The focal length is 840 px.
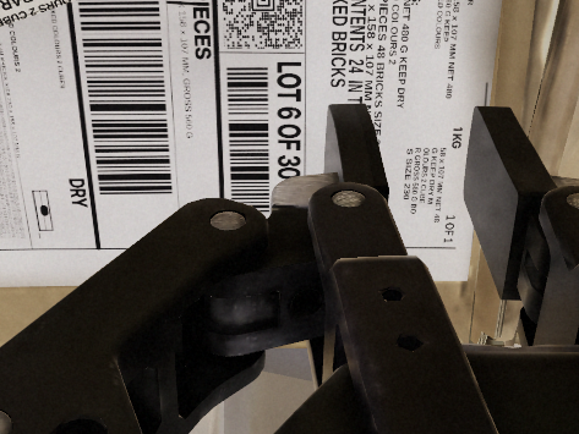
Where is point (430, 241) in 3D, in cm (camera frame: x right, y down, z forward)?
(4.2, 0.7, 25.3)

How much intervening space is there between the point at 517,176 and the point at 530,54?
0.279 ft

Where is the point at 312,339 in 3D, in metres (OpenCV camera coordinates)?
(0.004, 0.019, 0.132)

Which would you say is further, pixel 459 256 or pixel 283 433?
pixel 459 256

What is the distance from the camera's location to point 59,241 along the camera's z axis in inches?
9.92

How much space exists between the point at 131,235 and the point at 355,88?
0.08 metres

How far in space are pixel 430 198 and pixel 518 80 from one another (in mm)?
44

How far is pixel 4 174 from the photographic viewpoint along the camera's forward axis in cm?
24.2

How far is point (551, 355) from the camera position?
10.0cm

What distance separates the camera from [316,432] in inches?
3.46

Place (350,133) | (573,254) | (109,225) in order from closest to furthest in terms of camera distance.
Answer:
(573,254)
(350,133)
(109,225)

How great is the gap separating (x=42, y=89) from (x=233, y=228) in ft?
0.43

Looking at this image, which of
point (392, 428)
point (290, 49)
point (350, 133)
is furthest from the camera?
point (290, 49)

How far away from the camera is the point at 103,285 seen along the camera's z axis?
106mm

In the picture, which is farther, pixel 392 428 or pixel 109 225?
pixel 109 225

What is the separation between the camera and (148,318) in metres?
0.10

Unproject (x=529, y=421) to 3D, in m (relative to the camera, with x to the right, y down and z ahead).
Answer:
(0.026, 0.022, 0.089)

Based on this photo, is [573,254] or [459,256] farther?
[459,256]

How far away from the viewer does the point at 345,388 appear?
94 mm

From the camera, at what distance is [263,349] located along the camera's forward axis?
12.7cm

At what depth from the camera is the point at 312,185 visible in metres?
0.14

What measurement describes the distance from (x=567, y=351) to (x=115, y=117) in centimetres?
16.2

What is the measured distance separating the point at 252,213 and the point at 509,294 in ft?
0.17
